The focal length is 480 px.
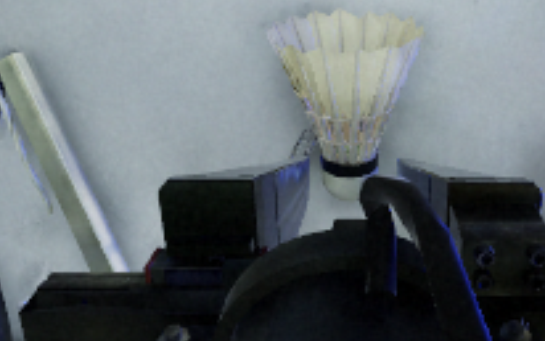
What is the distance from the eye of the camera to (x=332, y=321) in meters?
0.092

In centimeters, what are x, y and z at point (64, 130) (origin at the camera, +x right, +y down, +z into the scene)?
(-11.0, -2.6, 29.4)

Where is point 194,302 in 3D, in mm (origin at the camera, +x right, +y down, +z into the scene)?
(-18, 33, 140)

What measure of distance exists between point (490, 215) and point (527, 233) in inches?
0.45

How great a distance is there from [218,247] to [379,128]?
0.084 m

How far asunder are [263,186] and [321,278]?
0.050 metres

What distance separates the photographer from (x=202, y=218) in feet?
0.482

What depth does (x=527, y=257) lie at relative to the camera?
0.111 meters

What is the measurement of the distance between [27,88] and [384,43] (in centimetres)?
19.6

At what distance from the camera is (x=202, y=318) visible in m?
0.133

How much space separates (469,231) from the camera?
117mm

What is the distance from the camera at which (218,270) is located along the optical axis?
14.1 cm

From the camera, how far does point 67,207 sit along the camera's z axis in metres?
0.297

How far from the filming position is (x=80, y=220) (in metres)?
0.295

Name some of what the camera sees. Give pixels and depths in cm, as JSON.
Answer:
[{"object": "badminton shuttlecock", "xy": [326, 62], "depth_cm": 16.2}]
